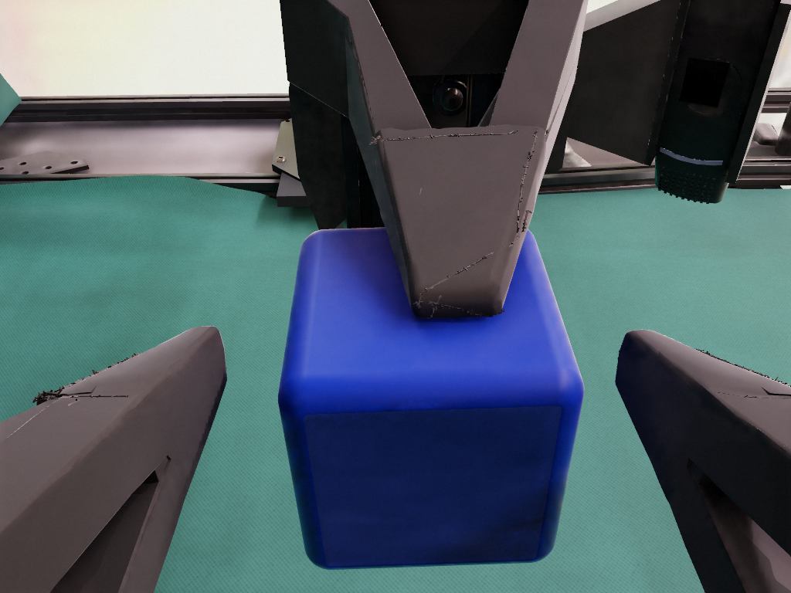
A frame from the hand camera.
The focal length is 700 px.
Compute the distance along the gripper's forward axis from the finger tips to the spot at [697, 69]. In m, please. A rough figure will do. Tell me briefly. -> The spot at [697, 69] is 0.16 meters ahead.
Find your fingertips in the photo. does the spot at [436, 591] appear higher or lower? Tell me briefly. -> The spot at [436, 591] is lower in the photo.
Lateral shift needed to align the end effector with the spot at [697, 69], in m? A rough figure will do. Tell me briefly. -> For the spot at [697, 69]: 0.10 meters to the right.
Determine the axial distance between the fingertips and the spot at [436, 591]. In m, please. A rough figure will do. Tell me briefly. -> Looks like 0.08 meters.
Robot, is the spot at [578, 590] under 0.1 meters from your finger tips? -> no
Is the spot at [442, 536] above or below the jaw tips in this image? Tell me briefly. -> In the image, the spot at [442, 536] is below the jaw tips.
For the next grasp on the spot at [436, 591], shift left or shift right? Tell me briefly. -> I'm going with right.
